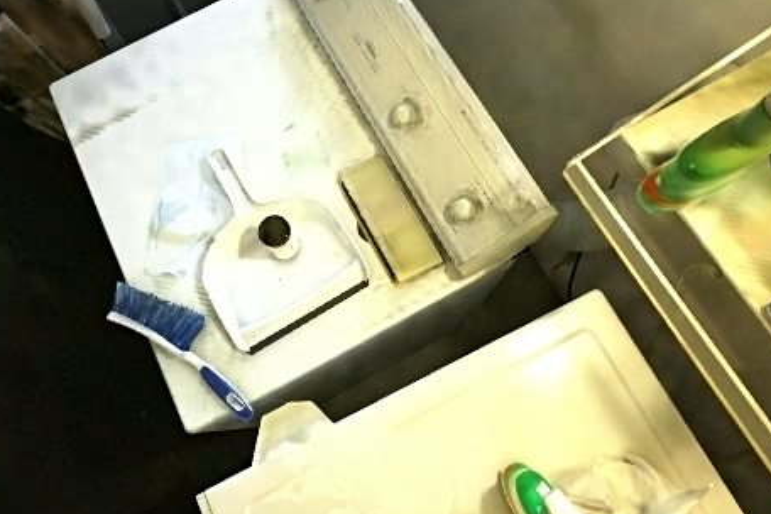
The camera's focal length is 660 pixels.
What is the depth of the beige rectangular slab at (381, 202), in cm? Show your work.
Actual span: about 21.8 cm
Edges: (359, 162), (421, 271)
Span in pixels = sqrt((421 - 359)^2 + (271 - 162)^2) = 125 px
Depth = focal length * actual span / span in pixels = 660 * 21.8 / 125 = 115.1 cm
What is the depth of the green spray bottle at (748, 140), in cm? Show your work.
Actual span: about 4.6 cm
Edges: (732, 116), (760, 159)
Span in pixels = sqrt((760 - 732)^2 + (159 - 116)^2) = 51 px
Depth = focal length * actual span / span in pixels = 660 * 4.6 / 51 = 59.5 cm
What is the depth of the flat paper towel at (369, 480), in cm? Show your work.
Actual span: about 28.1 cm
Edges: (255, 450), (451, 502)
Span in pixels = sqrt((451 - 255)^2 + (502 - 450)^2) = 203 px
Depth = focal length * actual span / span in pixels = 660 * 28.1 / 203 = 91.4 cm
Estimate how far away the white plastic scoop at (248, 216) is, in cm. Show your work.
Actual span: about 33.6 cm
Edges: (210, 152), (311, 320)
Span in pixels = sqrt((311 - 210)^2 + (320 - 152)^2) = 196 px
Depth = focal length * actual span / span in pixels = 660 * 33.6 / 196 = 113.1 cm
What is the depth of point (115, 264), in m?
2.142
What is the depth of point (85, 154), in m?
1.224
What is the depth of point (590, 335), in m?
0.948
